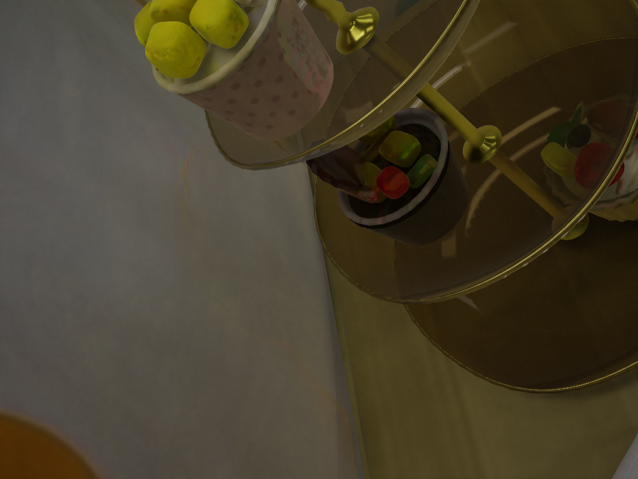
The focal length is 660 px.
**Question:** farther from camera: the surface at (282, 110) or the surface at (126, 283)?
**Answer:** surface at (126, 283)

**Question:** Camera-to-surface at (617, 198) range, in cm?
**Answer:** 37.1

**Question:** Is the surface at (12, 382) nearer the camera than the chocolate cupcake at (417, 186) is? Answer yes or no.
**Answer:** yes

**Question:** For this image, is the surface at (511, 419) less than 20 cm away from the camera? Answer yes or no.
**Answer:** no

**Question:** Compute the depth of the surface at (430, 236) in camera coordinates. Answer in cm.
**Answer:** 34.8

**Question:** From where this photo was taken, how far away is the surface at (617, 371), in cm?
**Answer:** 33.2

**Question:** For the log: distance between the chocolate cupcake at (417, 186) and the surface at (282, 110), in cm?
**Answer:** 8.3

